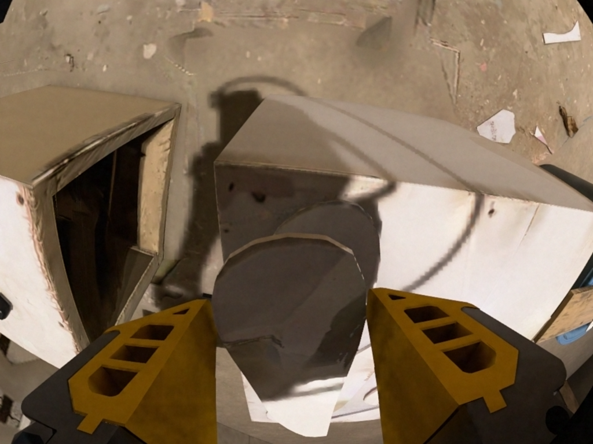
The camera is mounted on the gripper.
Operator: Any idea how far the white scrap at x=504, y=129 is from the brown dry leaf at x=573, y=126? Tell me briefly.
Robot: Just about 24.0 centimeters.
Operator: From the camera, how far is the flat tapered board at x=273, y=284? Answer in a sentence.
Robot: I'd estimate 8.0 centimeters.
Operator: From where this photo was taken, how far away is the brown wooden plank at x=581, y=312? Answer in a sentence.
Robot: I'd say 24.6 centimeters.
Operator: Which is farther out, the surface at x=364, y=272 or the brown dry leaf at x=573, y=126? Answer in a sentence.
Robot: The brown dry leaf at x=573, y=126 sits farther back.
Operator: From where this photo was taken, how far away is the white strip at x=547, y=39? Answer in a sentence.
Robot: The depth is 29.1 centimeters.
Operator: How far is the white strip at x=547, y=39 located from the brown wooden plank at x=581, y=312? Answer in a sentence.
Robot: My estimate is 50.1 centimeters.
